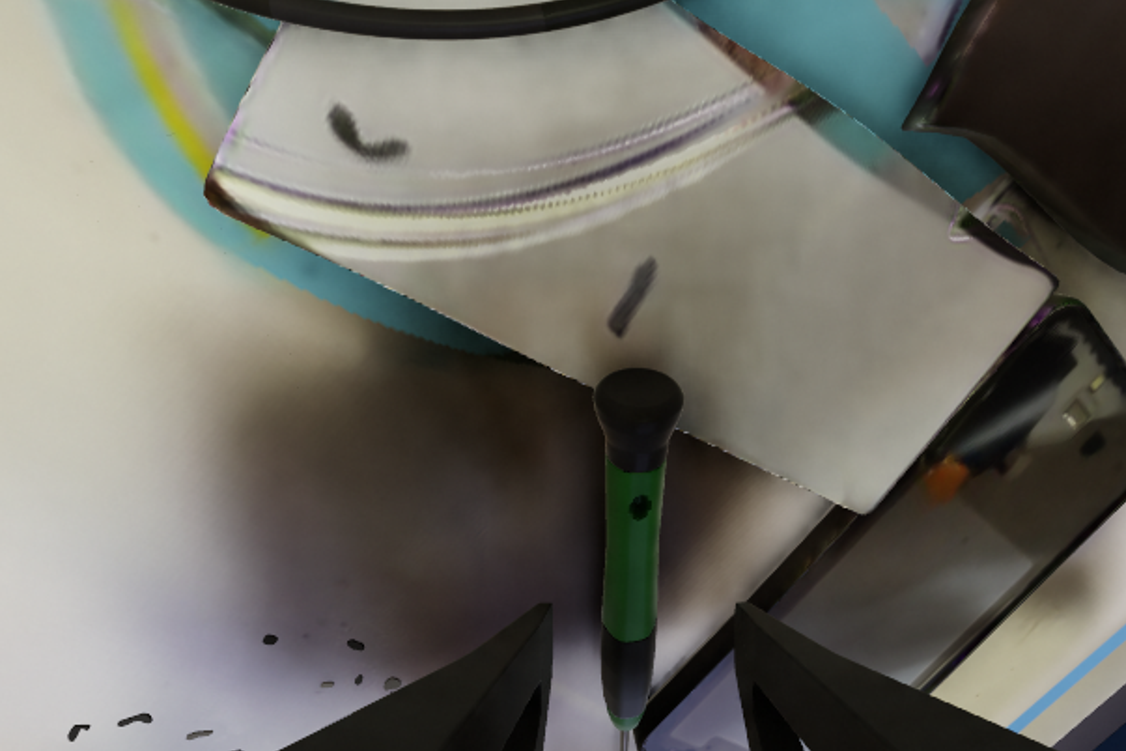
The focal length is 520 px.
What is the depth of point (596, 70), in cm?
9.0
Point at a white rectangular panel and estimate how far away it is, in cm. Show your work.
Location: (673, 135)
Edge pixels: (278, 26), (993, 365)
Apparent size = √((993 − 278)² + (365 − 26)²) = 791 px
True size ≈ 15.5 cm
Depth = focal length × true size ÷ apparent size = 520 × 15.5 ÷ 791 = 10.2 cm
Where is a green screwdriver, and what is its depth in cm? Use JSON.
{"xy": [635, 445], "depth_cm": 9.5}
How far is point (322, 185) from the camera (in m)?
0.087
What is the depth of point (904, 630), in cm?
15.1
